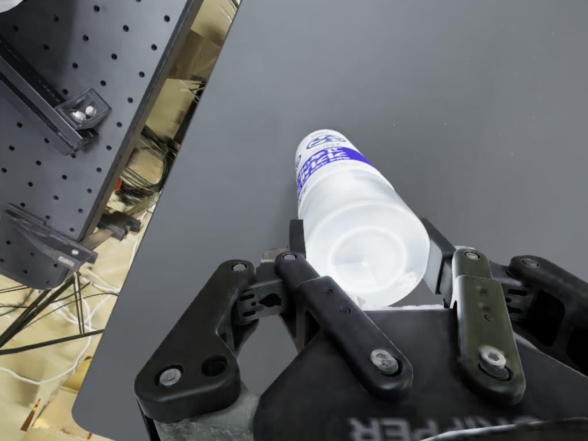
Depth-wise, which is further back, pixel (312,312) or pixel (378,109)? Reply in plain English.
I think pixel (378,109).

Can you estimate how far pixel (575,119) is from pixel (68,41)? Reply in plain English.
Around 55.9 cm.

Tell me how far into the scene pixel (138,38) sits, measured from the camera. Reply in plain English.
It's 32.1 cm away.

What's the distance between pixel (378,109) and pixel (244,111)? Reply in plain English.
roughly 15.3 cm

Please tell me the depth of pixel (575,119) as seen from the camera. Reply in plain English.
Its depth is about 37.3 cm.

